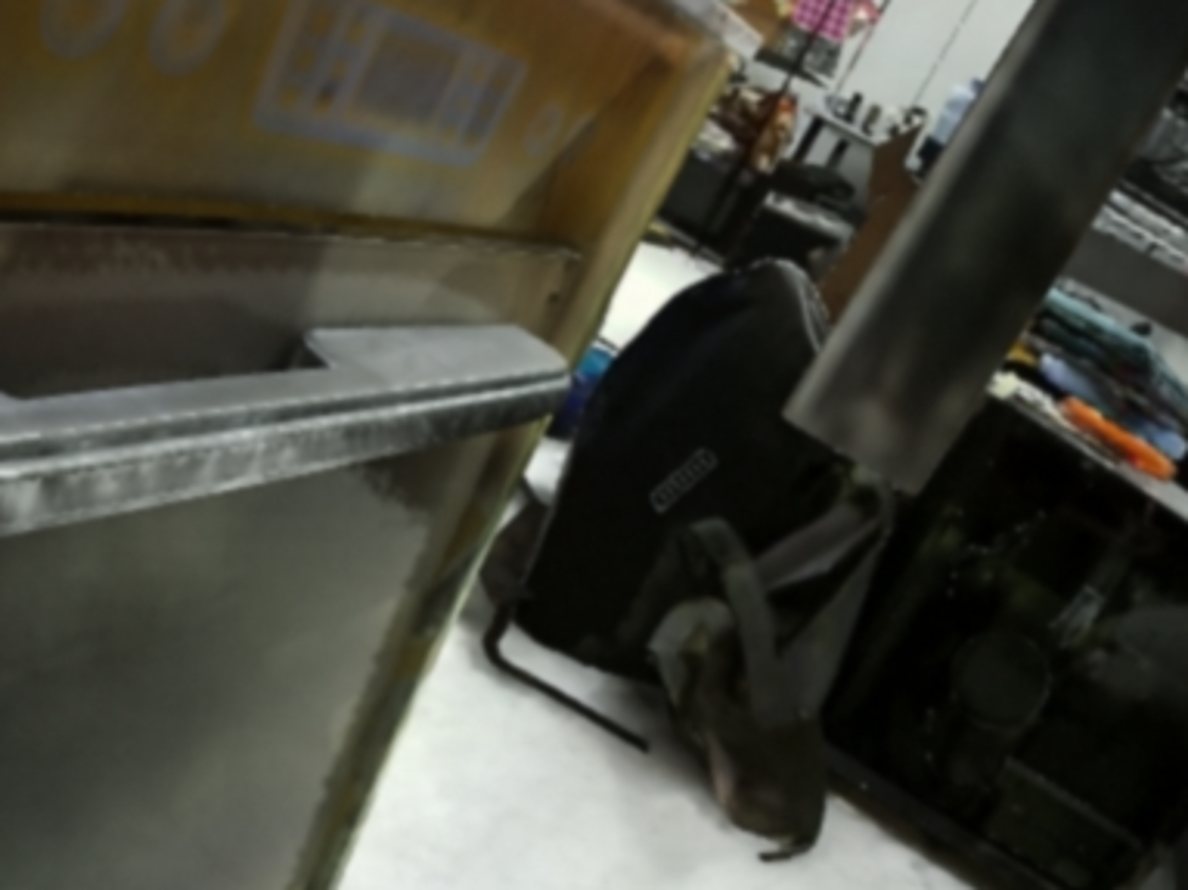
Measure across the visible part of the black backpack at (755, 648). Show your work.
Physical span ≈ 32.6 cm
Endpoints: (719, 801), (802, 452)
Span in pixels = √((802 - 719)² + (801 - 452)²) = 359 px
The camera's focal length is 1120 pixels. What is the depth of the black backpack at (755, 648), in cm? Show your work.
Depth = focal length · physical span / span in pixels = 1120 · 32.6 / 359 = 101.7 cm
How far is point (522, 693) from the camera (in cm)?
103.3
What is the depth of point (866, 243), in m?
1.496
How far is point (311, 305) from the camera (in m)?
0.263
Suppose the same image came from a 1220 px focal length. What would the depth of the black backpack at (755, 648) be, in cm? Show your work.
Depth = focal length · physical span / span in pixels = 1220 · 32.6 / 359 = 110.8 cm
